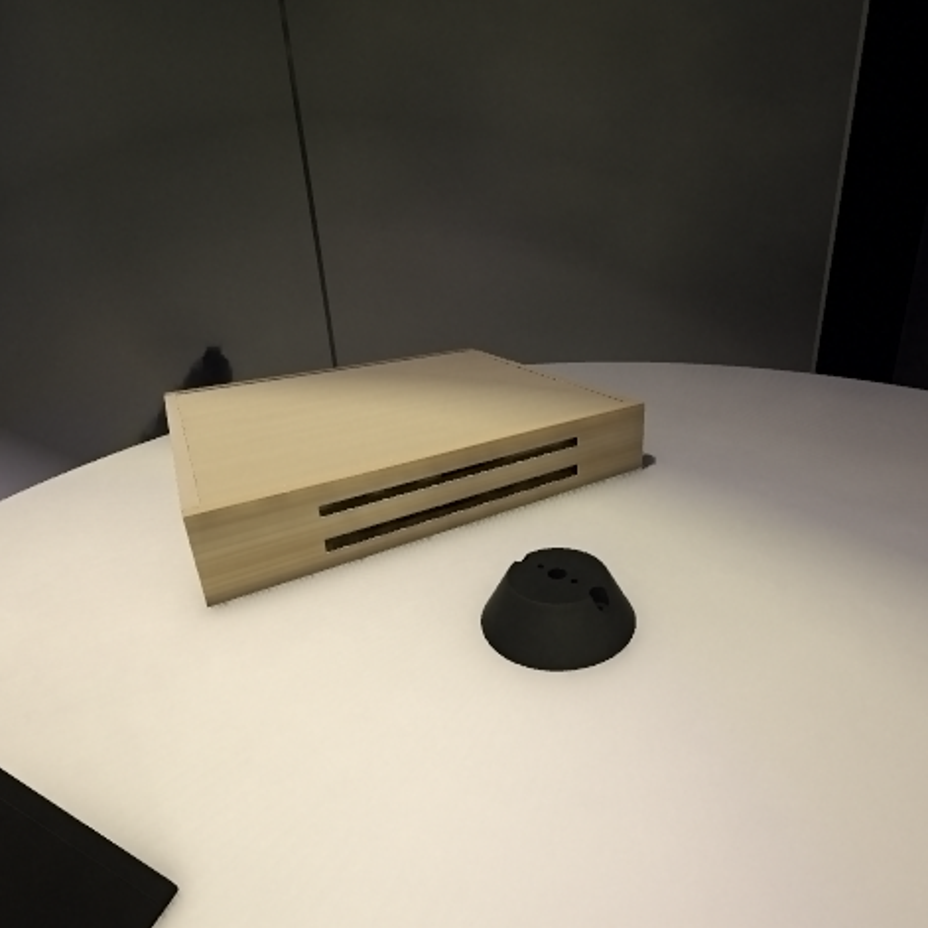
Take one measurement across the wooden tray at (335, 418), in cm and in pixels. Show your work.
Physical span: about 29.6 cm
Opposite edges: (179, 500), (643, 429)
Span in the image = sqrt((643 - 179)^2 + (500 - 429)^2) = 469 px
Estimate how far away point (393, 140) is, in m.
0.972
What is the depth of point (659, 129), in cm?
98.6
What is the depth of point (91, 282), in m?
1.027
